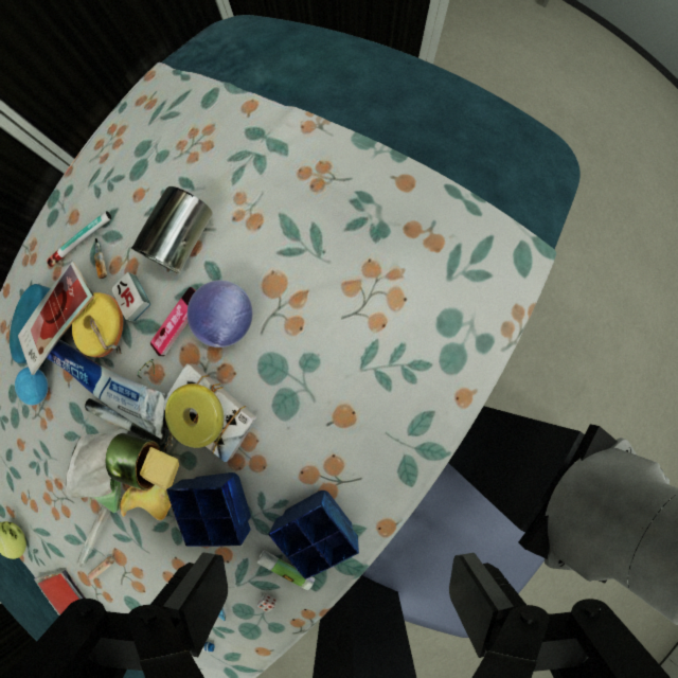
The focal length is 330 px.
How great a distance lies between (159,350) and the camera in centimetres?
33.1

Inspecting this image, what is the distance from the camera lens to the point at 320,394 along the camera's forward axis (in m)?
0.33

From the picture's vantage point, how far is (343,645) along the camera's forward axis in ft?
1.43

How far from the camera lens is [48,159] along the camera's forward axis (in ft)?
1.69

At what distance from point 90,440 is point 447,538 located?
2.501 ft

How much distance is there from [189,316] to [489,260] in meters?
0.32

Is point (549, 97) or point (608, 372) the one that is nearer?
point (608, 372)

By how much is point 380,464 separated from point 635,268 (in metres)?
1.55

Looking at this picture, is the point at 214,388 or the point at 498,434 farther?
the point at 498,434

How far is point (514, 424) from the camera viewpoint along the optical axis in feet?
1.60

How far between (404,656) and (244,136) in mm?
904

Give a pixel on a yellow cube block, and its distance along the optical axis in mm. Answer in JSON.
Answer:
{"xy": [165, 464], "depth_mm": 298}

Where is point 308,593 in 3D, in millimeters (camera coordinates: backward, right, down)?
(-314, -36, 301)

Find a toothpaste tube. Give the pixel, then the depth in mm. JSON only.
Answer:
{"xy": [109, 384], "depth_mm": 314}

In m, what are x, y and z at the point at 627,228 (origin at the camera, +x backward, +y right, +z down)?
(-1.078, 1.335, -0.512)

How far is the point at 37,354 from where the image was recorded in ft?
1.00

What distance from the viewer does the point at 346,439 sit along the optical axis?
0.33 metres

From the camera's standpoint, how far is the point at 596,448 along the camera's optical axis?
302 millimetres
